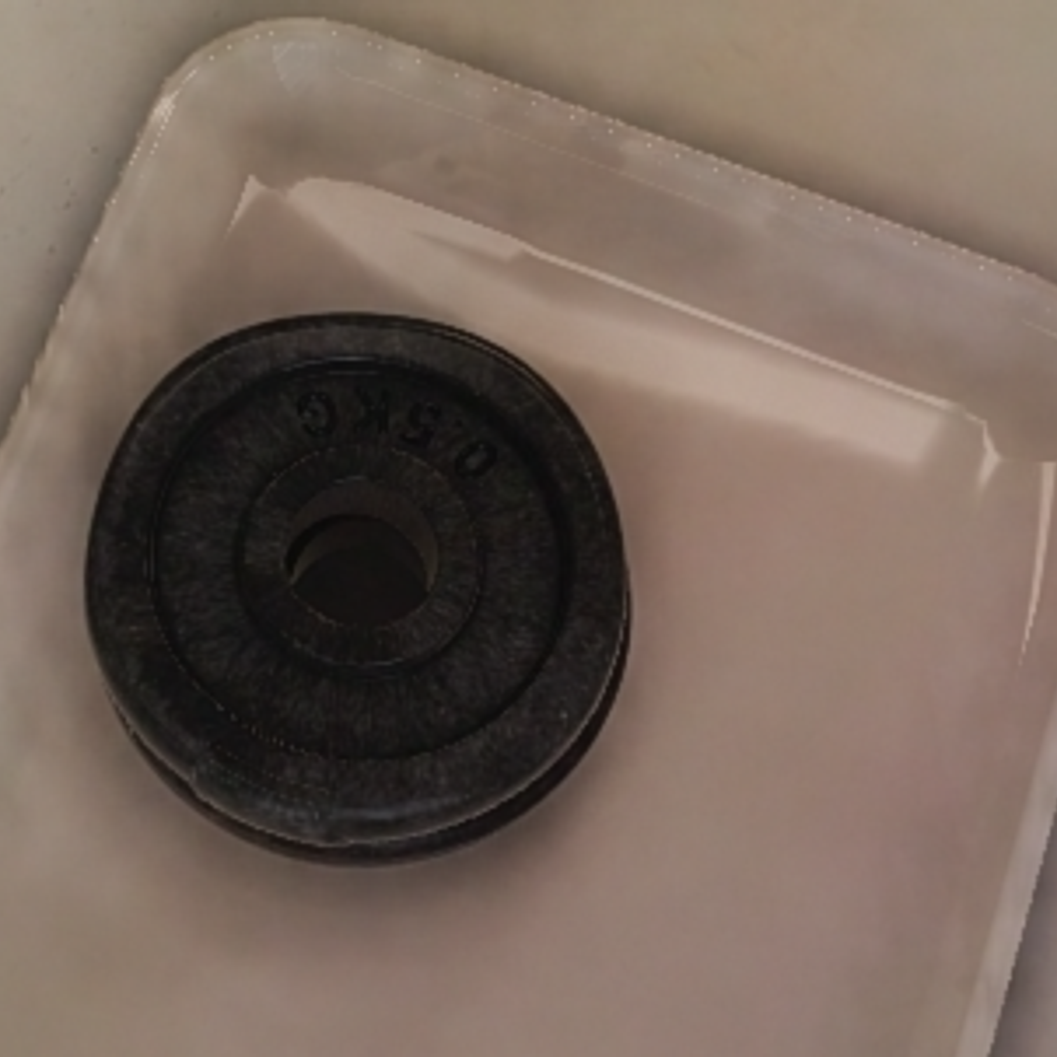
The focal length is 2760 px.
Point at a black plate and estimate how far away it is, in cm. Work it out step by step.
Position in the image: (267, 456)
Endpoints: (81, 579), (626, 579)
Apparent size = 626 − 81 = 545 px
True size ≈ 9.1 cm
Depth = focal length × true size / apparent size = 2760 × 9.1 / 545 = 46.1 cm
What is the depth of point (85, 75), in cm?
52.2
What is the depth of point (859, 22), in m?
0.546
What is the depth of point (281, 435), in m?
0.470
